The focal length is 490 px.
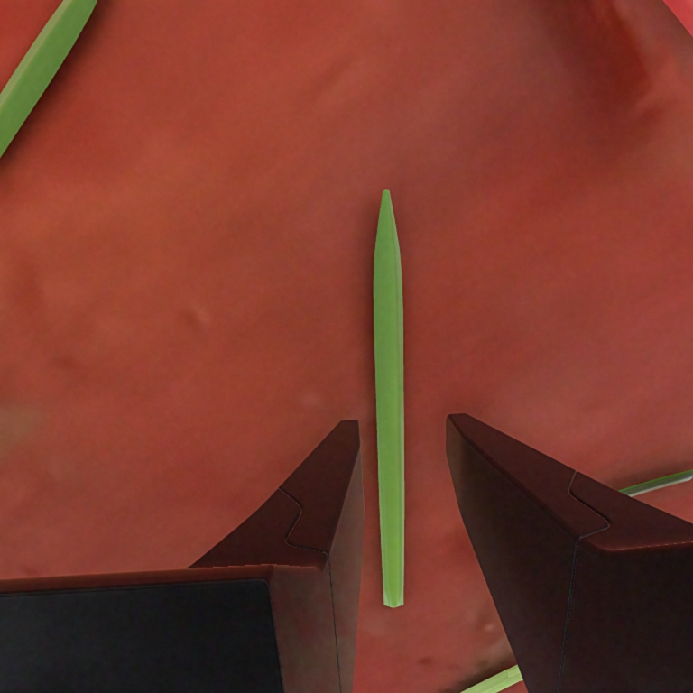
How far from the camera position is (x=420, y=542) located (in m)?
0.130

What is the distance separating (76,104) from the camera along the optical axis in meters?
0.094

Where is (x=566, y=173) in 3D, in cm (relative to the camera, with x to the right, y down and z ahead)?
(4.4, -3.4, 9.7)

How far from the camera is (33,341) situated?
112 millimetres

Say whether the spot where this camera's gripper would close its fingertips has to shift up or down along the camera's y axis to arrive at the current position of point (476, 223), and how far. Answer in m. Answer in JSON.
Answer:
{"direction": "up", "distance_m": 0.046}

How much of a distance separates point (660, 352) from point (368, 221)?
0.072 metres

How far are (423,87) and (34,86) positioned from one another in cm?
7.2

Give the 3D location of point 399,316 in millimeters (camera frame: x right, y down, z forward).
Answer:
(11, -7, 106)

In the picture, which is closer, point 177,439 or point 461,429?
point 461,429

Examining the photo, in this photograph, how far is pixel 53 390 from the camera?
0.116 m

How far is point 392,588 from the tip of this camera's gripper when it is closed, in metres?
0.051

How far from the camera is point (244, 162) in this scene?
97mm

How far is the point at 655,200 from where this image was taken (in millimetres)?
98

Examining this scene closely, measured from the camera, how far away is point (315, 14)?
0.289ft

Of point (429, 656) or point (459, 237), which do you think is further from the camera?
point (429, 656)

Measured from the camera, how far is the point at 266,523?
0.064 m

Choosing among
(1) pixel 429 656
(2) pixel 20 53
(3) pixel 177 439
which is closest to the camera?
(2) pixel 20 53

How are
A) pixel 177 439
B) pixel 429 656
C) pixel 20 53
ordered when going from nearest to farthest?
pixel 20 53 → pixel 177 439 → pixel 429 656

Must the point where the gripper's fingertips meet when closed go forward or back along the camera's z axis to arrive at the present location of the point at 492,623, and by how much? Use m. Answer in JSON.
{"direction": "forward", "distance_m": 0.031}

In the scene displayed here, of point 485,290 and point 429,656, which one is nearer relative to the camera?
point 485,290

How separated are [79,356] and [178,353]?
23 millimetres

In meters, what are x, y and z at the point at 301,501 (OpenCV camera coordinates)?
(-0.006, 0.022, 0.069)

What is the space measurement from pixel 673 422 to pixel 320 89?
0.357ft

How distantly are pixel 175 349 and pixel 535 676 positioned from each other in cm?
9.1

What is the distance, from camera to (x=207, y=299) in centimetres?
10.8

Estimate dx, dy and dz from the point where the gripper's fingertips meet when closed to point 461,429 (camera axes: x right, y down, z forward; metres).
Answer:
(0.010, -0.005, -0.014)
